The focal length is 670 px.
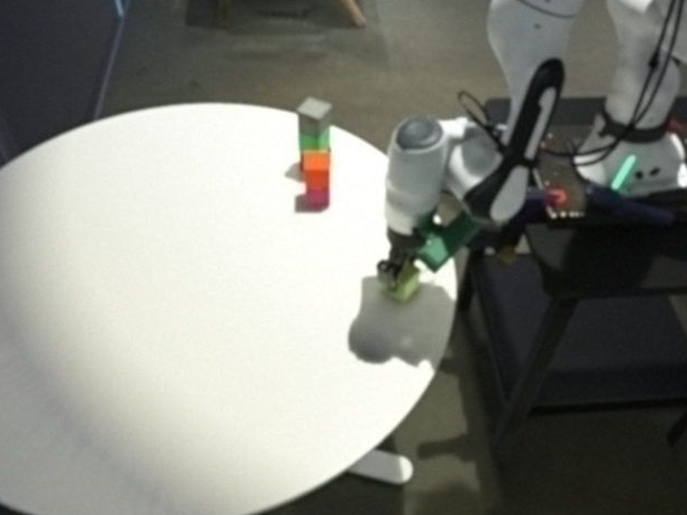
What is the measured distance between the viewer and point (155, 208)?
54.20 inches

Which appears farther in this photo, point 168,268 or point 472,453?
point 472,453

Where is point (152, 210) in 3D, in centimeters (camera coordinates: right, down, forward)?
(-38.4, -9.3, 137.2)

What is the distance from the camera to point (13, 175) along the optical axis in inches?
56.34

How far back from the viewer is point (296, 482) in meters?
1.001

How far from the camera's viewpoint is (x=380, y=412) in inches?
42.53

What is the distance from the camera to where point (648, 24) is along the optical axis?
1.097 meters

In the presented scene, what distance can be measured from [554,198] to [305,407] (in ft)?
2.047

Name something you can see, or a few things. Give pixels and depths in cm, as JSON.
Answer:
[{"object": "yellow green block", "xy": [413, 278], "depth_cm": 121.0}, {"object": "grey block", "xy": [319, 114], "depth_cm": 133.9}, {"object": "orange block", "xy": [320, 173], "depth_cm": 131.9}]

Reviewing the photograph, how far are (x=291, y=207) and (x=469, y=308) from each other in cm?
91.7

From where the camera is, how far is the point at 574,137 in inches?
56.70

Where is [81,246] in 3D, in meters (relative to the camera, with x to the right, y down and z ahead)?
(-0.498, -0.021, 1.305)

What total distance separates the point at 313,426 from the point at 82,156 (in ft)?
2.682

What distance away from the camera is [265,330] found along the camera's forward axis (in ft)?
3.882

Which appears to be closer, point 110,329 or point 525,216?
point 110,329

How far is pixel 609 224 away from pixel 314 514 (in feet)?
3.295

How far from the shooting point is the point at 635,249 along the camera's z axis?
127.1cm

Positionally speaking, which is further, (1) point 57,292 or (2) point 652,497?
(2) point 652,497
